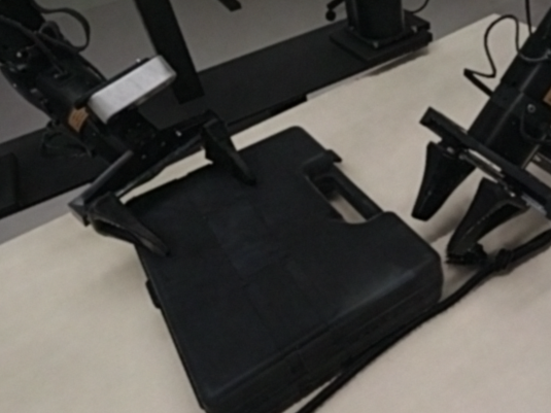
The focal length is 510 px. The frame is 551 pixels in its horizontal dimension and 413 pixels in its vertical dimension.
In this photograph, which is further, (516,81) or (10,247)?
(10,247)

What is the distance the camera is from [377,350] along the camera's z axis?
1.370ft

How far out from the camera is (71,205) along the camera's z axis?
48.7 centimetres

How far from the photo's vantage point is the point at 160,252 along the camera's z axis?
484 millimetres

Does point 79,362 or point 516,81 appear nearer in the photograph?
point 516,81

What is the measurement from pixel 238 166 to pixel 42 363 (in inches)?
9.65

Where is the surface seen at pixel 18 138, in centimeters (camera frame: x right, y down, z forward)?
(-35.3, -10.1, 80.6)

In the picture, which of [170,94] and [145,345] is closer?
[145,345]

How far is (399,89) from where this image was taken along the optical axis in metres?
0.710

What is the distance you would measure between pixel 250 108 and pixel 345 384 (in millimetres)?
429

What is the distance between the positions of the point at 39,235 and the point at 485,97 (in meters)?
0.576

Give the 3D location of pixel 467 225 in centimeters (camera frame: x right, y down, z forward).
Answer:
(16.2, 1.5, 40.6)

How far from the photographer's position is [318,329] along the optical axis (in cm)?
38.8

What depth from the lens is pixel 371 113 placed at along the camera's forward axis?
0.680 m

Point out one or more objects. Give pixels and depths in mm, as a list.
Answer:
- black case (236, 301): 427 mm

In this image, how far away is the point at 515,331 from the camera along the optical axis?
1.322 ft

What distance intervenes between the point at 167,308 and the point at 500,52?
1.978ft

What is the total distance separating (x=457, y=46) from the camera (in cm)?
76.2
